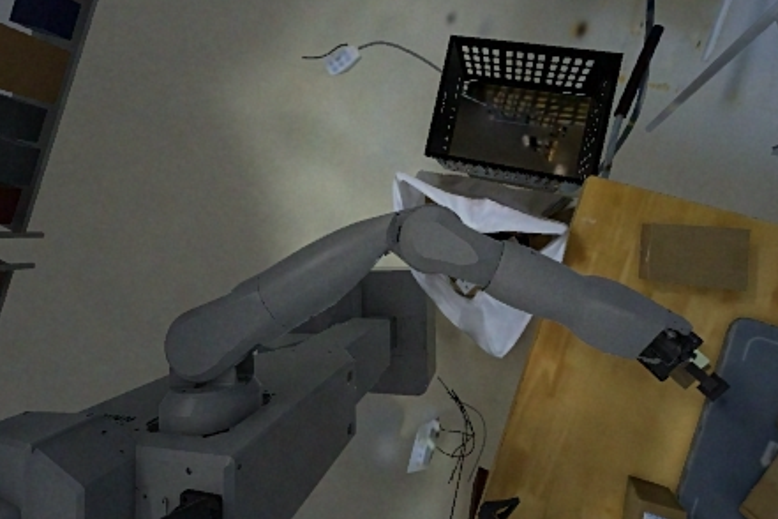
**Before the grasp: does the black plastic crate at <544, 149> fit within a 0.8 feet grip aperture?**
No.

**Where along the depth axis is the black plastic crate at <544, 149>, counting from the camera (feet)? Reply in plain English.**
The range from the camera to the black plastic crate at <544, 149> is 4.2 feet.

